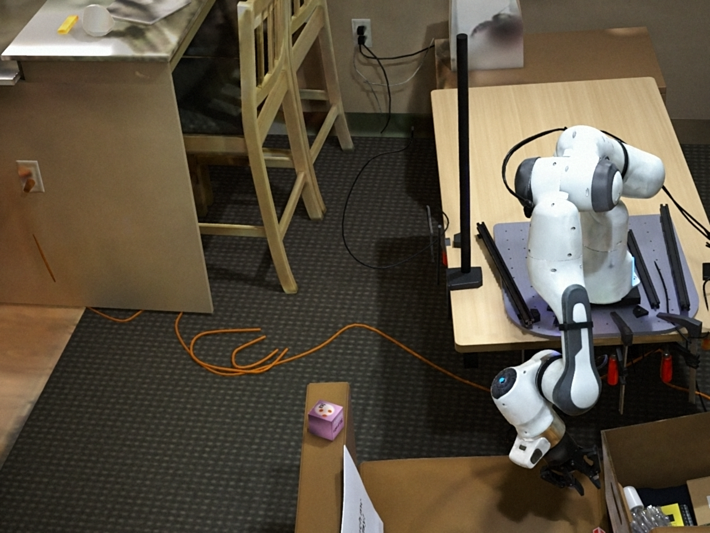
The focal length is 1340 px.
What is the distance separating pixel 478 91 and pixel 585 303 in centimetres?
158.4

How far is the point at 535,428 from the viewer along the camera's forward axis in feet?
8.914

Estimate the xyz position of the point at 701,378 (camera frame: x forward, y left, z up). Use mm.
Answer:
(4059, -1053, -339)

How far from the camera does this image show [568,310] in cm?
261.4

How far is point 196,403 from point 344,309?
0.623 metres

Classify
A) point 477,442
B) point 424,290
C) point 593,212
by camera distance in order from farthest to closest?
point 424,290 → point 477,442 → point 593,212

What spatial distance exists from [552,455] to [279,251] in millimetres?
1873

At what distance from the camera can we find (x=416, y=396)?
409.7cm

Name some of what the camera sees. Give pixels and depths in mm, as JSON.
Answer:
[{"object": "bar chair", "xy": [211, 131], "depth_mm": 4227}]

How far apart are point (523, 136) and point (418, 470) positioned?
1140 millimetres

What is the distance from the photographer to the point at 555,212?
8.578 feet

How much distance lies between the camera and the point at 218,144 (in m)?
4.246

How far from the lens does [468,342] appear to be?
314.6cm

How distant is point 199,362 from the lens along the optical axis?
4.285 metres

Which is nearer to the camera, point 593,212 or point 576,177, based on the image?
point 576,177

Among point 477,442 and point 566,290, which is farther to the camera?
point 477,442

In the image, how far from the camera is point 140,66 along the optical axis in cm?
396.4

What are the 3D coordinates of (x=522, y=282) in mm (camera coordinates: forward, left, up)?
(3296, -414, -39)
